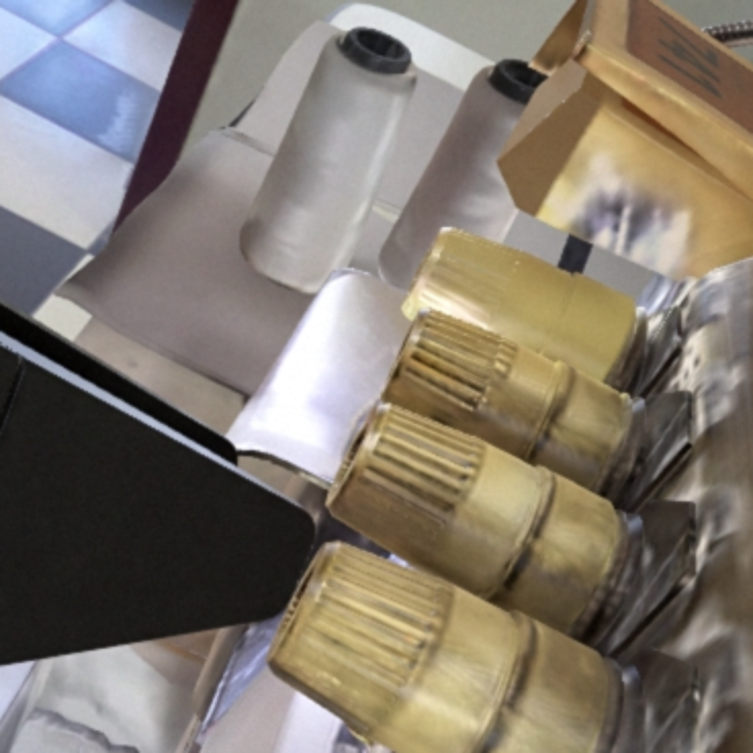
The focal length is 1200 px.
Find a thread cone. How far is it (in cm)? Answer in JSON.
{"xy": [318, 201], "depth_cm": 51.4}
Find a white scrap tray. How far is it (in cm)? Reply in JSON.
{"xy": [93, 684], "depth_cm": 38.4}
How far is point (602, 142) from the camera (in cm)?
21.1
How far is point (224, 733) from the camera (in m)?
0.275
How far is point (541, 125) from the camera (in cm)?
21.2
